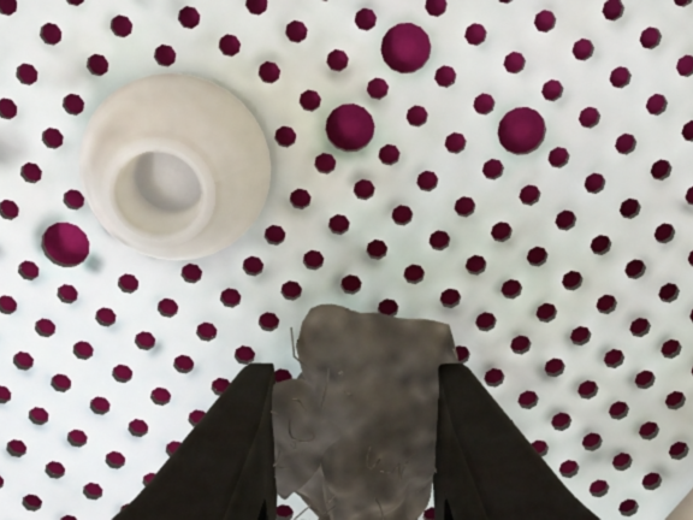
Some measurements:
1. Does the ray from the fingers go within 1 centimetre of the white perforated plastic panel at (214, 166)? True or false?
false
